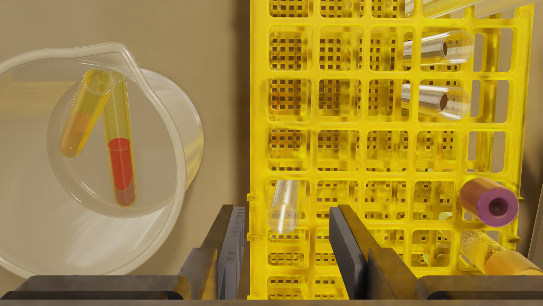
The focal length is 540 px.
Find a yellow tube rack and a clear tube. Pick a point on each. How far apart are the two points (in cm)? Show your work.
Yellow tube rack: pixel (481, 123), depth ≈ 21.4 cm
Clear tube: pixel (280, 221), depth ≈ 21.6 cm
Difference in the image plane ≈ 8.9 cm
Depth difference = 21.6 - 21.4 = 0.2 cm
Distance = √(difference in the image plane² + depth difference²) = √(8.9² + 0.2²) = 8.9 cm
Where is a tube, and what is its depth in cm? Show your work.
Position in the image: (431, 50)
Opposite edges: (446, 32), (448, 64)
Apparent size = √((448 - 446)² + (64 - 32)²) = 32 px
Real size ≈ 1.2 cm
Depth = focal length · real size / apparent size = 540 · 1.2 / 32 = 20.2 cm
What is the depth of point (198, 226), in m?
0.285
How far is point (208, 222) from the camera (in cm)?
28.5
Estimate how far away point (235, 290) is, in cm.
13.0
